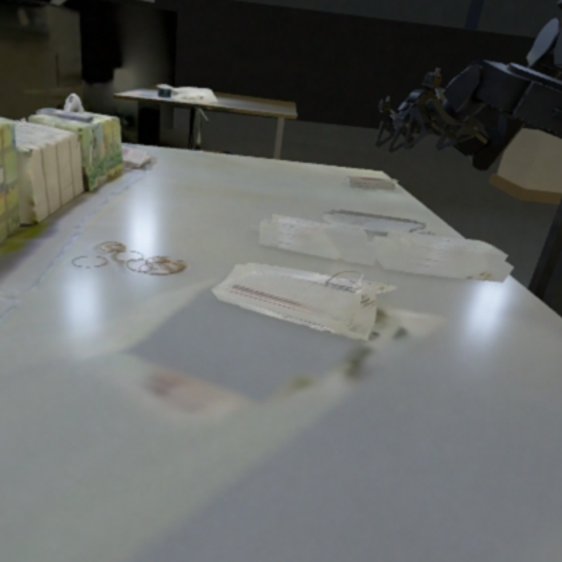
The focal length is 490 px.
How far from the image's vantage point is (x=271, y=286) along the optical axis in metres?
0.73

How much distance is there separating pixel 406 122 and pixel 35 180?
3.551 feet

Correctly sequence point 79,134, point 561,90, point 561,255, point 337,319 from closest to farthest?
point 337,319 < point 561,90 < point 79,134 < point 561,255

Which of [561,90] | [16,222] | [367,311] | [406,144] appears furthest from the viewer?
[406,144]

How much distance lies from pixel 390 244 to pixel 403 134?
649 mm

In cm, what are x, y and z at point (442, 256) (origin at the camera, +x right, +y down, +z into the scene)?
(31.3, -4.7, 97.0)

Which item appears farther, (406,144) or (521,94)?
(406,144)

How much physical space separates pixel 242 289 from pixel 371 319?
194mm

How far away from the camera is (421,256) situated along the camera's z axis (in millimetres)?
972

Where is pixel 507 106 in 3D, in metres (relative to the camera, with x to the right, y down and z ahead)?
(0.403, -0.311, 0.895)

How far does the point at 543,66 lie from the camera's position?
1.44m

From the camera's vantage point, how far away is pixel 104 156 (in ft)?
4.44

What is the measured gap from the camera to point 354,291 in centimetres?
76.0

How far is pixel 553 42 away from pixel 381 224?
72.5cm

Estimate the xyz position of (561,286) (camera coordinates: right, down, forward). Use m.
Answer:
(0.787, 0.015, 1.422)

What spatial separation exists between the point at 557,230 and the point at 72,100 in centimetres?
143.2

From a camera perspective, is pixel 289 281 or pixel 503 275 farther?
pixel 503 275

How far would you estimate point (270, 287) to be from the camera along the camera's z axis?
728mm

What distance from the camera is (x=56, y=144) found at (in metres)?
1.05

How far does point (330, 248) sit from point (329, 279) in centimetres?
23.1

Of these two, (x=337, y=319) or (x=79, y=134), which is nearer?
(x=337, y=319)

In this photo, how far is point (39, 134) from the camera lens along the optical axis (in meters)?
1.07

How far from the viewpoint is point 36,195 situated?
3.176ft
